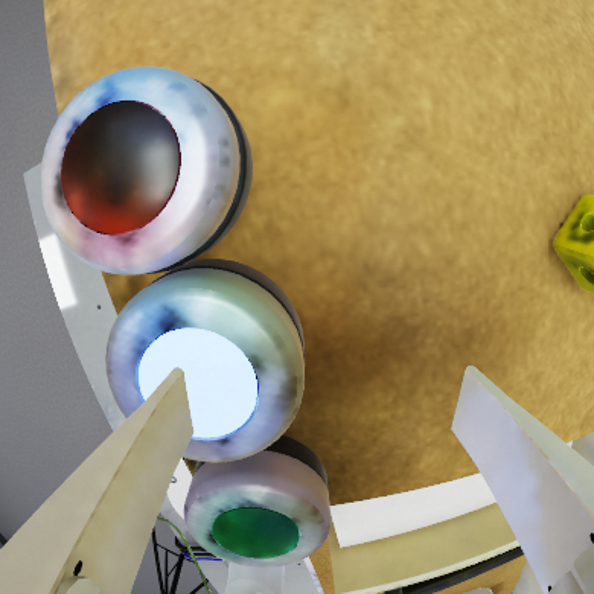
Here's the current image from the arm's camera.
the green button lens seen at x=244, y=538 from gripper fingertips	102 mm
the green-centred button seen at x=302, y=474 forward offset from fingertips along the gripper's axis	44 mm
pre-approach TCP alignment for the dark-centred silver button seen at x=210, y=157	30 mm to the left and 57 mm up
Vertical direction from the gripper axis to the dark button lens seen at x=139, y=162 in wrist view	Up
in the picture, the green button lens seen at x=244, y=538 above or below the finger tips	Below
